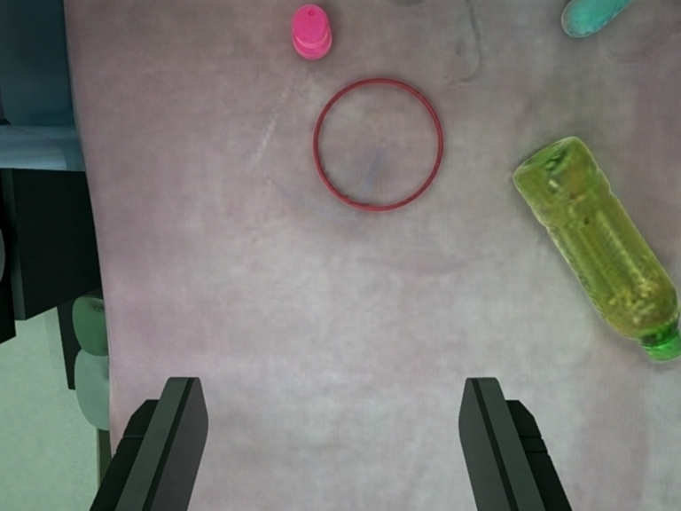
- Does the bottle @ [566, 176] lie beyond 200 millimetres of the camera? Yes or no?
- Yes
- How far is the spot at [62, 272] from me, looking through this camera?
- 531 millimetres
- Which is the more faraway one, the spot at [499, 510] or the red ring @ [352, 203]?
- The red ring @ [352, 203]
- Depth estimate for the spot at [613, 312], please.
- 425 millimetres
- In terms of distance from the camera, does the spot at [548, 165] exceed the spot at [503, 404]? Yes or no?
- Yes
